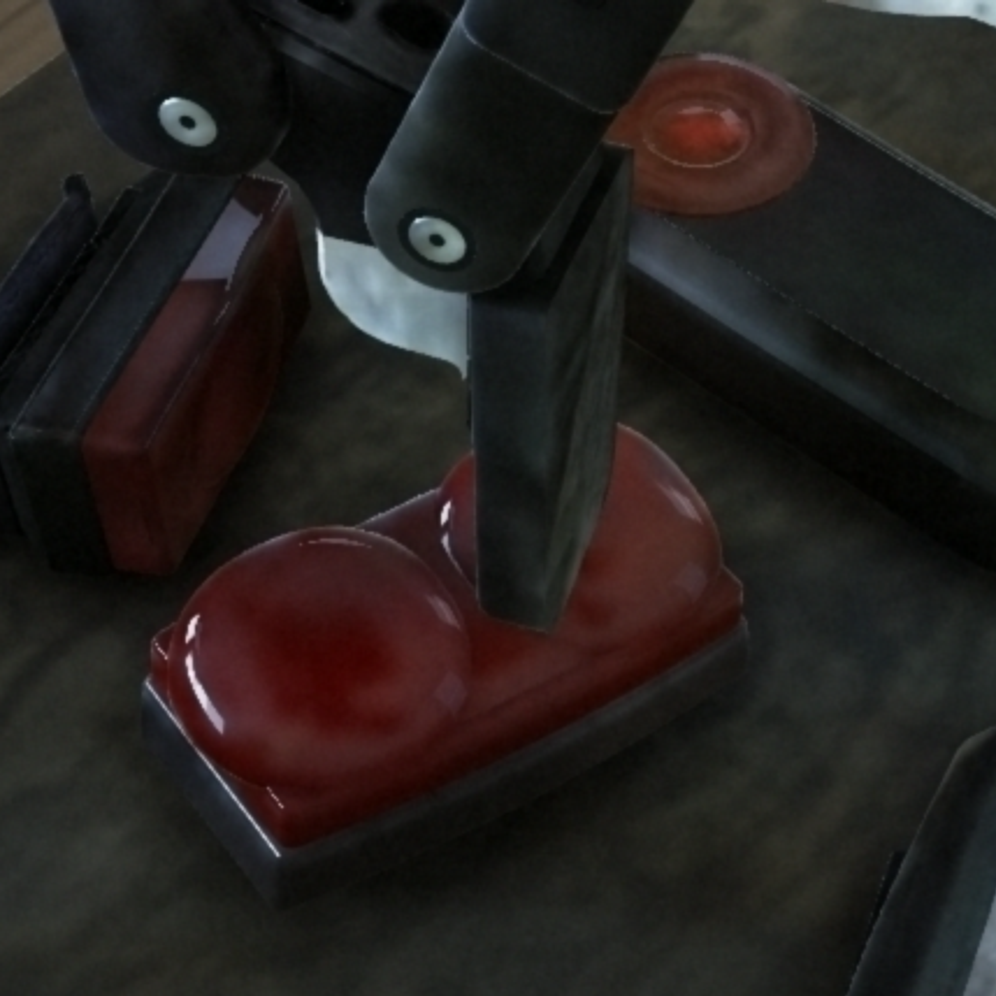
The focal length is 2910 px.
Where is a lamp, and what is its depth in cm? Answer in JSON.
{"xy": [94, 337], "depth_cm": 34.8}
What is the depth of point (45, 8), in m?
1.596
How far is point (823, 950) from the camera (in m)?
0.330
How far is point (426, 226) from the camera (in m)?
0.205
